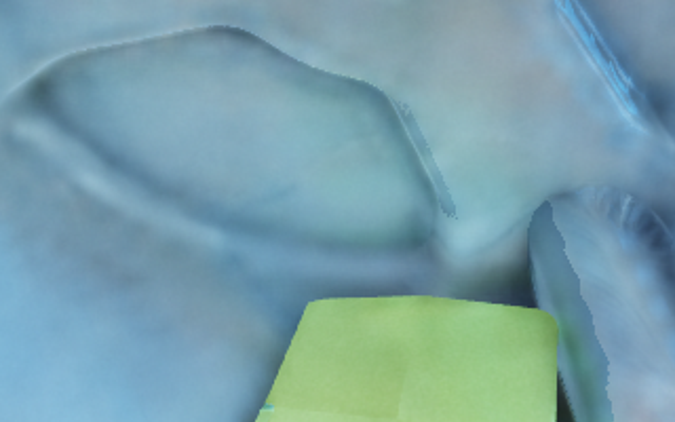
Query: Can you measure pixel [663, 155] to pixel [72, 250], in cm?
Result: approx. 15.0cm
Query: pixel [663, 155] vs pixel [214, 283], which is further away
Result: pixel [214, 283]
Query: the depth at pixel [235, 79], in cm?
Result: approx. 18.4cm
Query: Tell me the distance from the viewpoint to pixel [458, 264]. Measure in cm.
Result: approx. 20.3cm
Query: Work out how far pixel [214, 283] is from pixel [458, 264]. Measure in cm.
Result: approx. 6.8cm
